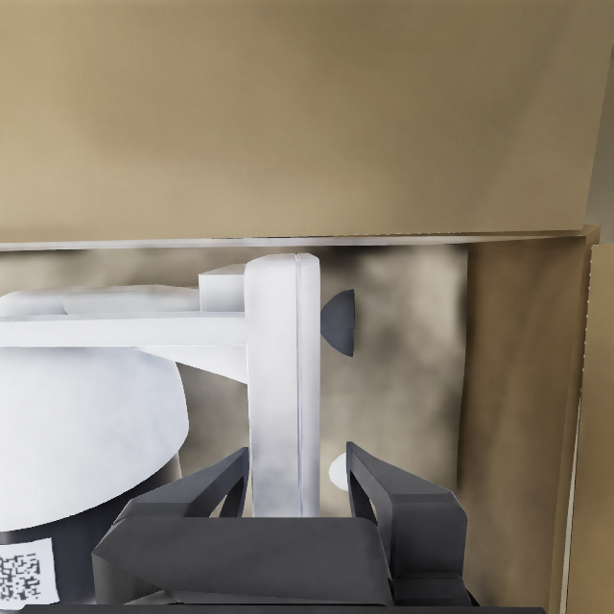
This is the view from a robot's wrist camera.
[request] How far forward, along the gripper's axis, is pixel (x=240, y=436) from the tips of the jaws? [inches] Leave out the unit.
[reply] 3.0
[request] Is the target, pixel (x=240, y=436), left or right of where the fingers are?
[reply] left
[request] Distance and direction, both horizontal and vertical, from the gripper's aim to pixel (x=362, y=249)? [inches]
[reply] 1.7 right; 4.0 up
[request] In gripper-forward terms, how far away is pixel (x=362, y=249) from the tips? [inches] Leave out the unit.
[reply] 3.3
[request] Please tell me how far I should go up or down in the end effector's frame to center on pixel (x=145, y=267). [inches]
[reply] 3.5 up
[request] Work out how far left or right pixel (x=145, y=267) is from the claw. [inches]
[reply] 4.2 left
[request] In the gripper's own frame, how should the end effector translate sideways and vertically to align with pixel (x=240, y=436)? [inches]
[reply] 1.8 left; 1.4 down
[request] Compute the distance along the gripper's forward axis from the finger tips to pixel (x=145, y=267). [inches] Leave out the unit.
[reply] 3.1
